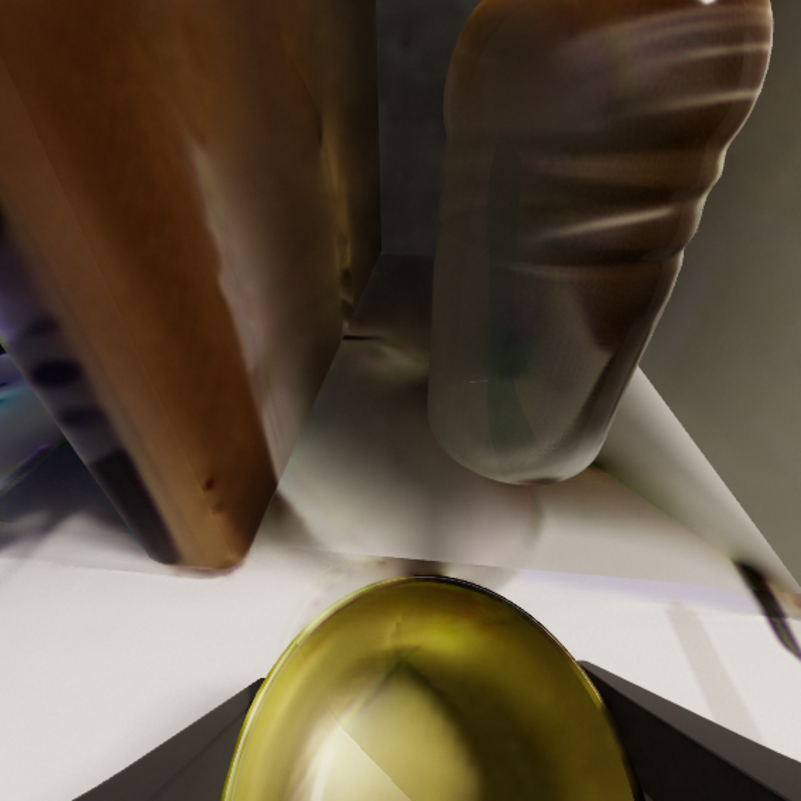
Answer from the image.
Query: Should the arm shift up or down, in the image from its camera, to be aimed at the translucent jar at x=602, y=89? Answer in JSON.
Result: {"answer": "up"}
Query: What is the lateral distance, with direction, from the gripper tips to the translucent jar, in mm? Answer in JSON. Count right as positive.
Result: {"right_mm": 40}
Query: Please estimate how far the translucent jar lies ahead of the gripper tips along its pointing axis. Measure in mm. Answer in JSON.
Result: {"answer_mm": 18}
